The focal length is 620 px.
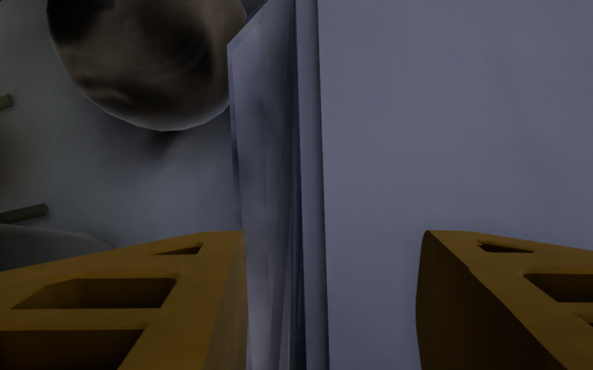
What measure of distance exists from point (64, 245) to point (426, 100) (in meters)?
0.125

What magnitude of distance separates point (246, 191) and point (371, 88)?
0.219 ft

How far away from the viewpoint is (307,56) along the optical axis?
0.132 m

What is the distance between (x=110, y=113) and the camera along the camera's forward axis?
22.8 centimetres

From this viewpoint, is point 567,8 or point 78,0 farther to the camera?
point 78,0

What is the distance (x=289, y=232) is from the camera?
17.4 centimetres

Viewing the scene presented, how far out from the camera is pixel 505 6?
131mm

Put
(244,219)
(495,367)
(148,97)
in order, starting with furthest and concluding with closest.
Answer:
(148,97), (244,219), (495,367)

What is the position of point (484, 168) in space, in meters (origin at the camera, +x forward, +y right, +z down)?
(0.127, 0.038, -0.003)

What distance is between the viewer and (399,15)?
131 millimetres

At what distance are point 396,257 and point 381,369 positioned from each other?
0.88 inches

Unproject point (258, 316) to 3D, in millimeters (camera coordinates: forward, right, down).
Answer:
(180, -11, 38)

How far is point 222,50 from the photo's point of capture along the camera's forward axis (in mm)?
209

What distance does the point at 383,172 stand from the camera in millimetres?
127

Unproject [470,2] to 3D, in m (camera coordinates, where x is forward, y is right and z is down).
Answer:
(0.131, 0.037, -0.039)

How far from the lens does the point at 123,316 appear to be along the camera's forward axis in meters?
0.043

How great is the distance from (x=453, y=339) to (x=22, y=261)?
0.427ft

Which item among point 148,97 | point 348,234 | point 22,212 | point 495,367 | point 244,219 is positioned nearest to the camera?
point 495,367

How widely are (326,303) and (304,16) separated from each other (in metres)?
0.061

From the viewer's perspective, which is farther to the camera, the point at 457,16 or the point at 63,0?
the point at 63,0

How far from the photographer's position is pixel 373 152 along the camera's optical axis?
0.127 m

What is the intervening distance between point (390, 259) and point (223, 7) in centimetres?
12.1

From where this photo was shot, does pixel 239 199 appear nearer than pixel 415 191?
No
